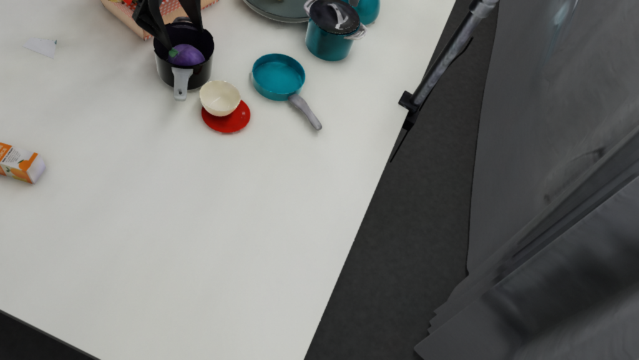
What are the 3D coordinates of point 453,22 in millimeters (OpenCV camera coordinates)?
(697, -816, 2617)

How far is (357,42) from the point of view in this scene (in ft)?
3.97

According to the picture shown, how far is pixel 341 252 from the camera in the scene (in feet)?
2.96

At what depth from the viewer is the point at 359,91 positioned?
1124 millimetres

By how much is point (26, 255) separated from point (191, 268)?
253mm

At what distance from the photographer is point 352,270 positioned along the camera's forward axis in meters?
1.75

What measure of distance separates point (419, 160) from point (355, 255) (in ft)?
1.75

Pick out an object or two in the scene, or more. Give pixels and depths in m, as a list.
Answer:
- beige round dish (214, 92): 1.014 m
- teal frying pan (276, 85): 1.081 m
- toy juice carton (14, 159): 0.827 m
- dark pot lid (343, 16): 1.105 m
- teal pot (328, 44): 1.110 m

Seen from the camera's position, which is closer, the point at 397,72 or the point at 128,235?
the point at 128,235

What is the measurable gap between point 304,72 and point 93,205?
0.52m

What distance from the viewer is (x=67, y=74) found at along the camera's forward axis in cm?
98.9

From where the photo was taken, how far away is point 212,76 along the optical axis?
3.481ft

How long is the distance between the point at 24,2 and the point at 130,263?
2.131 feet

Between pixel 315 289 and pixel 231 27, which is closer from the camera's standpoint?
pixel 315 289

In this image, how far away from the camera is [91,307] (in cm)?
76.8

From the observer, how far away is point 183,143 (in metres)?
0.96

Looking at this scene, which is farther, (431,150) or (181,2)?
(431,150)

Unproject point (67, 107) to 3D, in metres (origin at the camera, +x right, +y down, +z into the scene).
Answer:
(-0.473, -0.137, 0.949)
